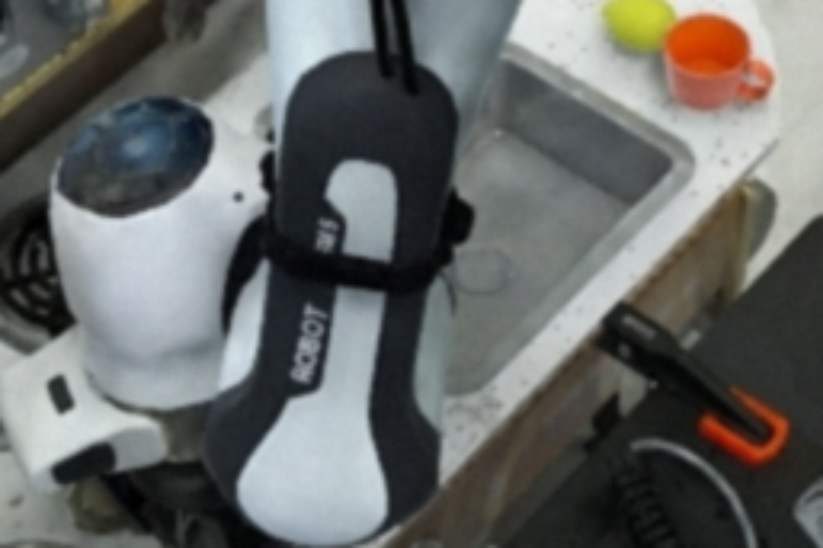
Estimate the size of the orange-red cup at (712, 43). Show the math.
Actual size ≈ 6.3 cm
Opposite edges: (705, 13), (726, 101)
Size in the image = √((726 − 705)² + (101 − 13)²) = 90 px
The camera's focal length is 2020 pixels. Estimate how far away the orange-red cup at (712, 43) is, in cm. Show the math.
Distance from the camera = focal length × actual size / size in the image = 2020 × 6.3 / 90 = 141.4 cm
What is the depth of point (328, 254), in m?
0.729
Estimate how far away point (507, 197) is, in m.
1.396
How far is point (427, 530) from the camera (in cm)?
119.6
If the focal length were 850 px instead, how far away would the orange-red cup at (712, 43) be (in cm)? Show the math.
Distance from the camera = focal length × actual size / size in the image = 850 × 6.3 / 90 = 59.5 cm
